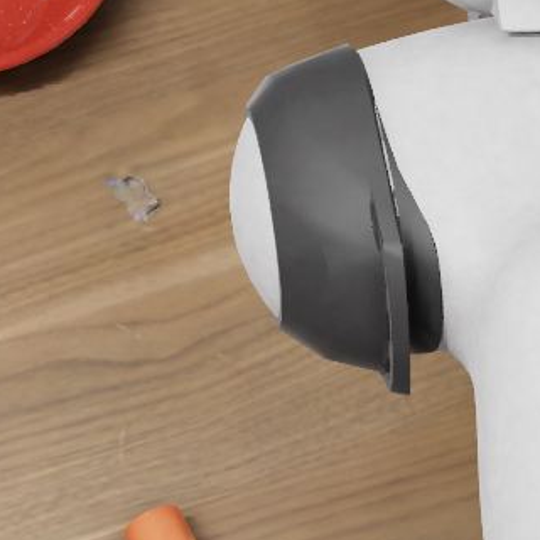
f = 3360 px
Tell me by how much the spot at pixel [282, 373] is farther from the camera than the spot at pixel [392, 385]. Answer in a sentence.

It's 46.4 centimetres deeper.

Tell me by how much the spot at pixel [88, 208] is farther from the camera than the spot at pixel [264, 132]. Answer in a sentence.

It's 49.5 centimetres deeper.

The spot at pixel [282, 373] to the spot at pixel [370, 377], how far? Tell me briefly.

4.0 centimetres or so.

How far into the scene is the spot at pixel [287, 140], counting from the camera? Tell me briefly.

Around 106.8 centimetres.

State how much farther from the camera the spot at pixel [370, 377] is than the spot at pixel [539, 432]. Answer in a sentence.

The gap is 54.4 centimetres.

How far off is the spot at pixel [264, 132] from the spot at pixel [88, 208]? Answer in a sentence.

It comes to 50.2 centimetres.

